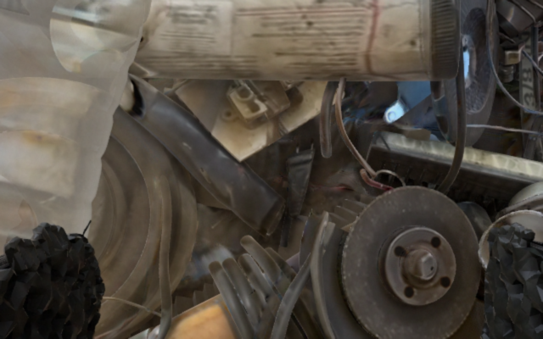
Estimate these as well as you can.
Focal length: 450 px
Prompt: What is the distance between the dark grey tube at pixel (x=149, y=113) and the point at (x=188, y=52), measured point to point?
(A) 2.2 centimeters
(B) 4.7 centimeters
Response: (B)

Prompt: What is the distance between the camera and the dark grey tube at pixel (x=149, y=113)?
(A) 13.3 centimeters
(B) 27.9 centimeters
Response: (B)

Prompt: I'm wondering how far the point at (x=449, y=230) is from the point at (x=450, y=35).
(A) 5.0 centimeters
(B) 2.3 centimeters
(C) 10.7 centimeters
(D) 22.8 centimeters
Response: (C)

